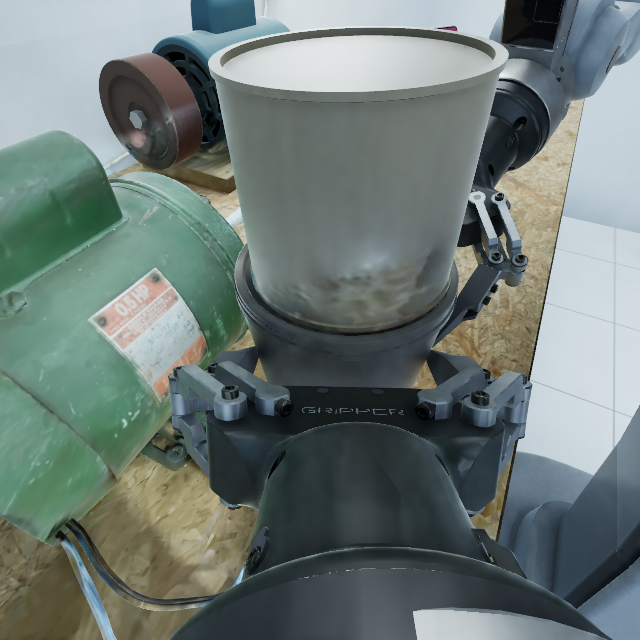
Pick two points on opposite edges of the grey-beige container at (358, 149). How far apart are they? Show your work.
Actual size ≈ 14.2 cm
Opposite edges: (358, 26), (358, 333)
Size in pixels = 333 − 26 = 307 px
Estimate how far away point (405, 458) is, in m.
0.081
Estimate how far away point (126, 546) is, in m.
0.269
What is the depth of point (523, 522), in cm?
73.1
